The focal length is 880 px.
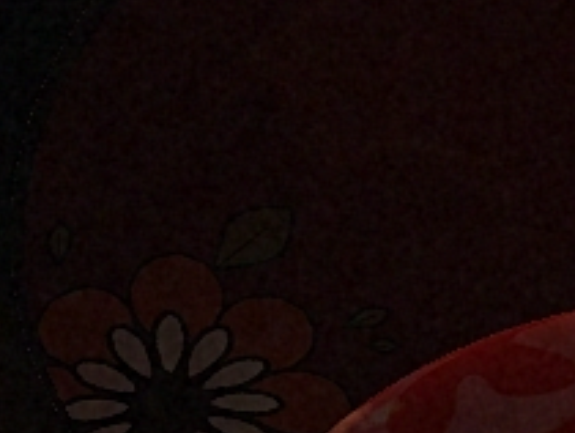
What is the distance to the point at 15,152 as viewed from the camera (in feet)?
0.525

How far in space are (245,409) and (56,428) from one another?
0.143ft

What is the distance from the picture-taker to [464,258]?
14.6 cm

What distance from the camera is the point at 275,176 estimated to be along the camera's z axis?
0.467ft

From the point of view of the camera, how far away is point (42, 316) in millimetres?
149

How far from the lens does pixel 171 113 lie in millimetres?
135

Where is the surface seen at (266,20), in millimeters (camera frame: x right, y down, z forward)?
(-3, -27, 127)

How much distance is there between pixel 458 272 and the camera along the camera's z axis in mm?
147

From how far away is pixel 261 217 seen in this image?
147 mm

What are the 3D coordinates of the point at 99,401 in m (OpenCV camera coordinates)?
(-0.036, 0.035, 0.162)

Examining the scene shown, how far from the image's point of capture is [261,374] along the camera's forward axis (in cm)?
16.4

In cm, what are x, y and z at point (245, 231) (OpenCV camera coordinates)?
(-0.7, 0.3, 14.8)

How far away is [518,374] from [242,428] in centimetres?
10.9

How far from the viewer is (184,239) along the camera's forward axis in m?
0.150
